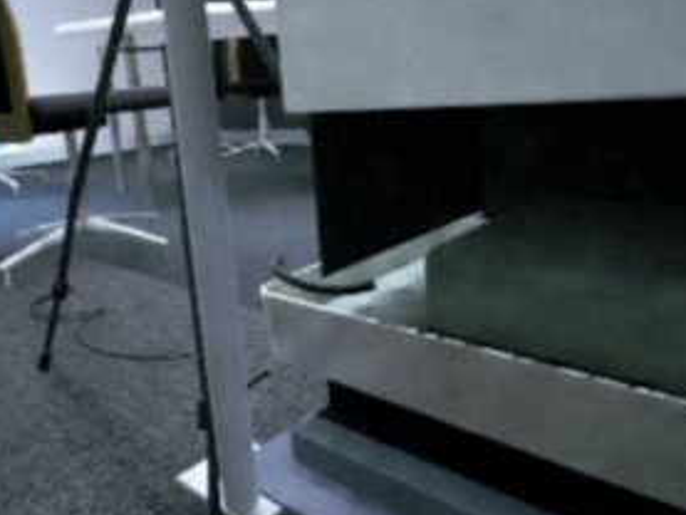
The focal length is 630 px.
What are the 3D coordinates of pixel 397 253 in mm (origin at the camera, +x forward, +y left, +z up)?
(921, -74, 7)

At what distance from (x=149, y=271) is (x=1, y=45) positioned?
672mm

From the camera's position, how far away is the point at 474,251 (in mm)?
622

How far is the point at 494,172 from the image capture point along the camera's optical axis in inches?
37.99

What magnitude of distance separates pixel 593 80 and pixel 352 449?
1.317ft

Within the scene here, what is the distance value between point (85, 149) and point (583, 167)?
2.419ft

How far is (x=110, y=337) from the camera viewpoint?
1221mm

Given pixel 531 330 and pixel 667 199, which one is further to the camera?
pixel 667 199

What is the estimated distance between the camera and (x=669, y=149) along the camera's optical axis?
810mm

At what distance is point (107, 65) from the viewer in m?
0.897

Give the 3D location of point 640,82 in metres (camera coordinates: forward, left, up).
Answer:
(0.430, -0.192, 0.115)

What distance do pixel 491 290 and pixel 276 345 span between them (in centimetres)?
25.7

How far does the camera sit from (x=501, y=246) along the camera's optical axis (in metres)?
0.625

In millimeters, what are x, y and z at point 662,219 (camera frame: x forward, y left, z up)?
(683, -325, 41)

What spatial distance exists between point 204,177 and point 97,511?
44.3cm

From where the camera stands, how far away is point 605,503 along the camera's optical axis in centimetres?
52.9

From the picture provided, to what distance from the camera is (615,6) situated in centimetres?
42.6

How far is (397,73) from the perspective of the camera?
54.3 centimetres

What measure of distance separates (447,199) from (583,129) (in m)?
0.197
